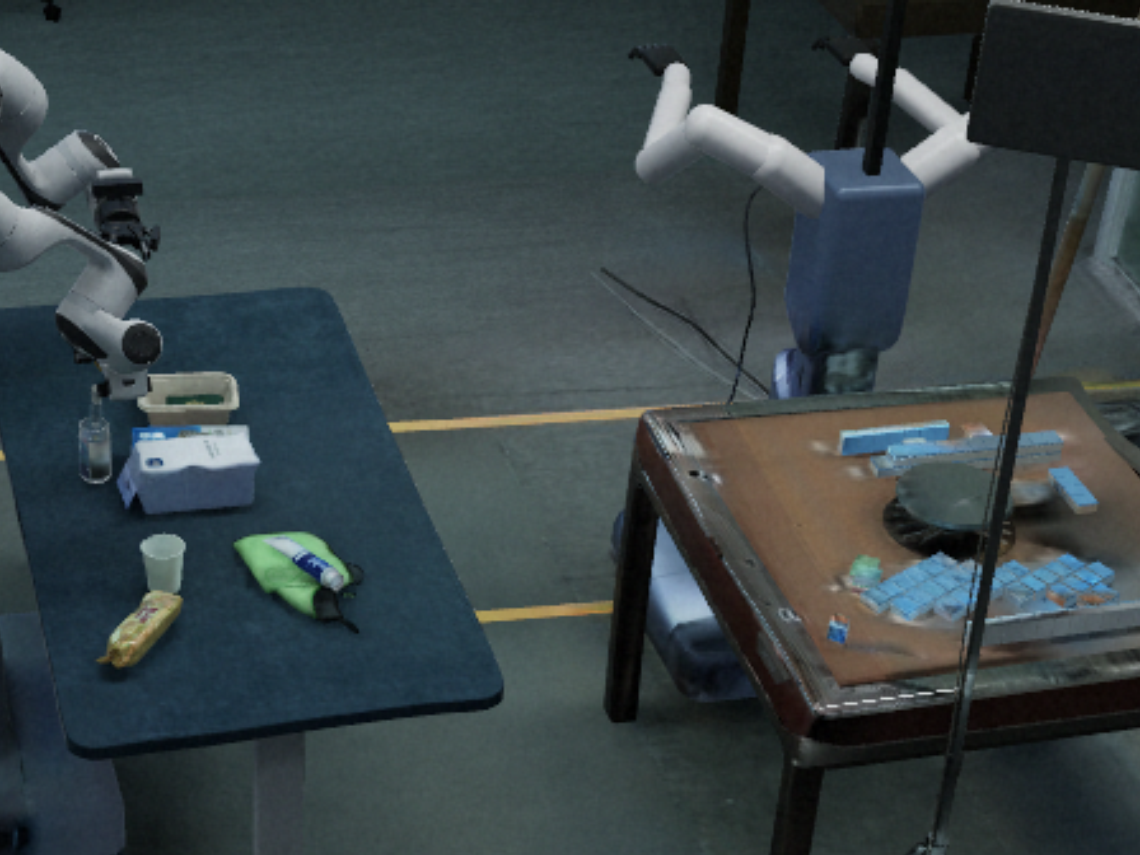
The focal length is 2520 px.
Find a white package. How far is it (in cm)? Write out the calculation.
Position in the image: (189, 472)
Edge pixels: (117, 479), (256, 467)
Apparent size = sqrt((256 - 117)^2 + (479 - 467)^2) = 140 px
Actual size ≈ 26.0 cm
Distance = focal length * actual size / apparent size = 2520 * 26.0 / 140 = 468.0 cm
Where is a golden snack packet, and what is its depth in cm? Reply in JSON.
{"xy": [153, 622], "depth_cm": 419.1}
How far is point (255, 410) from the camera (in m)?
4.859
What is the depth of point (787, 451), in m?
4.937
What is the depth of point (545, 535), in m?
5.947
